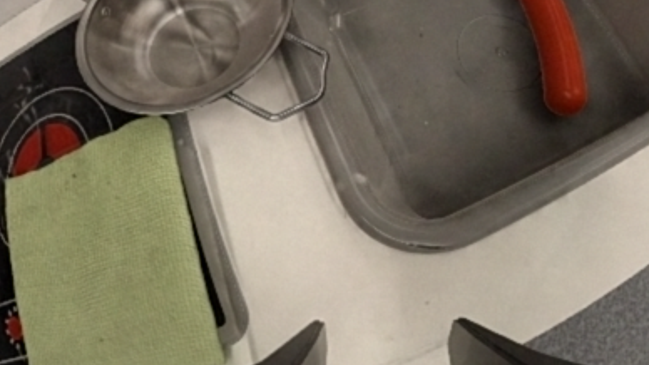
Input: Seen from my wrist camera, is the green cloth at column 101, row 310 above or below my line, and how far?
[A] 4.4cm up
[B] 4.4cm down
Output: B
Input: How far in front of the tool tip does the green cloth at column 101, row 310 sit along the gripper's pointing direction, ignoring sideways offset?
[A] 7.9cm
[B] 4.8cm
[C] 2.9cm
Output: C
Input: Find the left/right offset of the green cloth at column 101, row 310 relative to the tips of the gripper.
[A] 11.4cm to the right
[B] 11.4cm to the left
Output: B
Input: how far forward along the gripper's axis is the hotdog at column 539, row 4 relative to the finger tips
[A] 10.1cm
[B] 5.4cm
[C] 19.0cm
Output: C
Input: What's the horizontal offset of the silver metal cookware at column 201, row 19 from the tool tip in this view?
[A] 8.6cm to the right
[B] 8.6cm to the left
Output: B
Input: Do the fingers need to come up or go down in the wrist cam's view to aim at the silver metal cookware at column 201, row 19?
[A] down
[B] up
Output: B
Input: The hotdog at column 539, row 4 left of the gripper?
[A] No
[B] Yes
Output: A
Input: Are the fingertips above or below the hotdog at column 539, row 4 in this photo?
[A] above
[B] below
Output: B
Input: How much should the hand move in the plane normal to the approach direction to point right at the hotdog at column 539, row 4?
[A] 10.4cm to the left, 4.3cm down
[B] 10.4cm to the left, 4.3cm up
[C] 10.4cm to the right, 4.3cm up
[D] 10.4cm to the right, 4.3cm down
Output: C
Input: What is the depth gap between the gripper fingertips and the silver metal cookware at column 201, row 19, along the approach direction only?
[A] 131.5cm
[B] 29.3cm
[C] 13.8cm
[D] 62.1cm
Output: C
